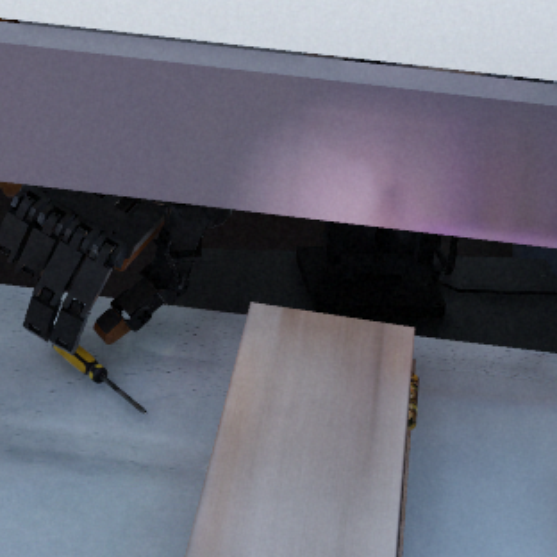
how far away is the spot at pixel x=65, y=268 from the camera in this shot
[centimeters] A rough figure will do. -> 197 cm
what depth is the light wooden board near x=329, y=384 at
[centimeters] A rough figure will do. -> 197 cm
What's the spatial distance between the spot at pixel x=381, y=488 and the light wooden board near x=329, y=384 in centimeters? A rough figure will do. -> 19 cm
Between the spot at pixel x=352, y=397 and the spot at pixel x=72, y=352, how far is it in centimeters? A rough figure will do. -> 29 cm
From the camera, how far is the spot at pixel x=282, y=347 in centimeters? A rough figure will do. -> 203 cm
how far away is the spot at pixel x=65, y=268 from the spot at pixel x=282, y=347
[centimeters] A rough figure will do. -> 23 cm
